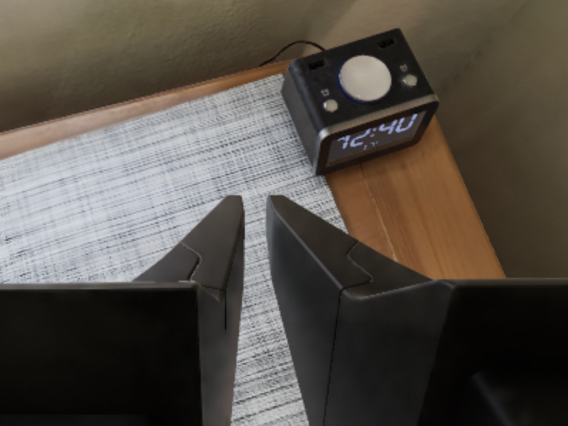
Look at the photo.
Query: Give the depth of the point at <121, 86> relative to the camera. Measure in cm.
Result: 48
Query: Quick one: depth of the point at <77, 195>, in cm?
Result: 35
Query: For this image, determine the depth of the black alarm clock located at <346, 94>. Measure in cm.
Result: 33
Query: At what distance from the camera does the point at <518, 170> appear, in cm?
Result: 72
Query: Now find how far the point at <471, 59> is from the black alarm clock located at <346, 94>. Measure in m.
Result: 0.50
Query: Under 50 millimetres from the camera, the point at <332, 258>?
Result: No.
